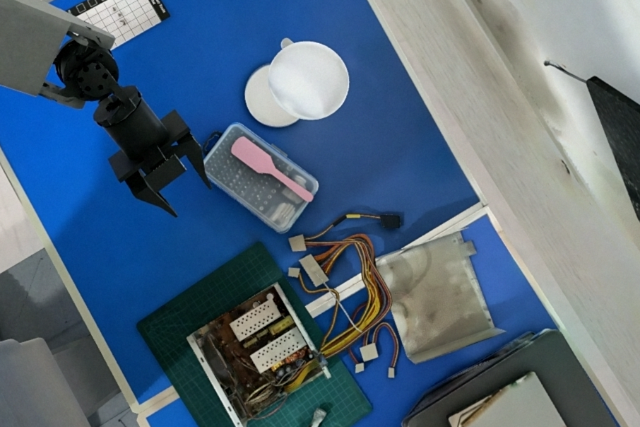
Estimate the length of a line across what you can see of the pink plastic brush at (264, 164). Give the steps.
Real span ≈ 13.7 cm
Edge pixels: (234, 142), (312, 199)
Apparent span = sqrt((312 - 234)^2 + (199 - 142)^2) = 97 px
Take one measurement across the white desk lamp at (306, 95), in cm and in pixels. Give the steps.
Real span ≈ 9.8 cm
Edge pixels: (270, 62), (328, 115)
Apparent span = sqrt((328 - 270)^2 + (115 - 62)^2) = 79 px
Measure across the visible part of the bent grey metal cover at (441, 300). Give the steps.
Real span ≈ 16.0 cm
Edge pixels: (421, 242), (458, 349)
Apparent span = sqrt((458 - 421)^2 + (349 - 242)^2) = 113 px
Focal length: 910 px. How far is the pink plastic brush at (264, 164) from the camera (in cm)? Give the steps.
Depth = focal length * real span / apparent span = 910 * 13.7 / 97 = 128.5 cm
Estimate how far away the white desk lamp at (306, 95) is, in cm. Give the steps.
Depth = focal length * real span / apparent span = 910 * 9.8 / 79 = 112.9 cm
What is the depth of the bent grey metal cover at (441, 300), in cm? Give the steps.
Depth = focal length * real span / apparent span = 910 * 16.0 / 113 = 128.8 cm
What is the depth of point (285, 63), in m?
1.14
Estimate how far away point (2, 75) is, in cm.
96.3
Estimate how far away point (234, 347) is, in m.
1.30
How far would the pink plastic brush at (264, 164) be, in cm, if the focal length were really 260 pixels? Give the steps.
Depth = focal length * real span / apparent span = 260 * 13.7 / 97 = 36.7 cm
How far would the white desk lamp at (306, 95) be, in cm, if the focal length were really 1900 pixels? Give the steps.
Depth = focal length * real span / apparent span = 1900 * 9.8 / 79 = 235.7 cm
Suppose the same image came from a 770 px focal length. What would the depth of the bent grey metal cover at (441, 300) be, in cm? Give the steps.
Depth = focal length * real span / apparent span = 770 * 16.0 / 113 = 109.0 cm
